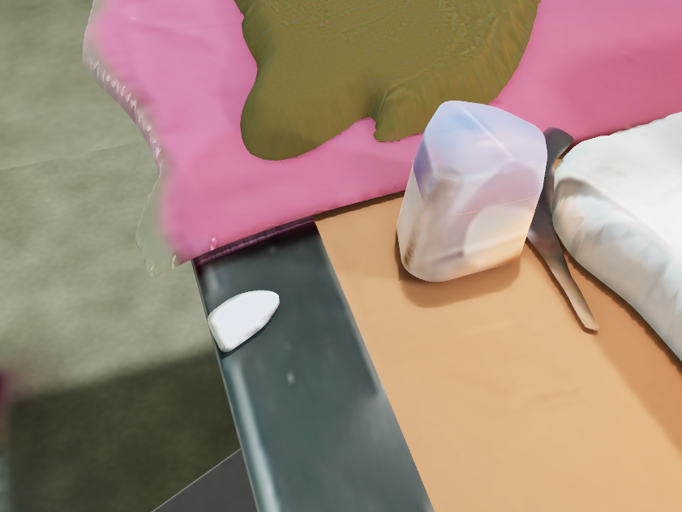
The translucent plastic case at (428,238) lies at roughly 36cm from the camera.
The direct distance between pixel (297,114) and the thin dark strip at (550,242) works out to 14cm.
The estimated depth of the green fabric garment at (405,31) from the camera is 48cm.
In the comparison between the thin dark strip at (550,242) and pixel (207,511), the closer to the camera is the thin dark strip at (550,242).
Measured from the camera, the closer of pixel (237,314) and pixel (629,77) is pixel (237,314).
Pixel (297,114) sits 43cm from the camera.
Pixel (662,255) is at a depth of 34cm.
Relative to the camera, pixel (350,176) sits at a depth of 42cm.
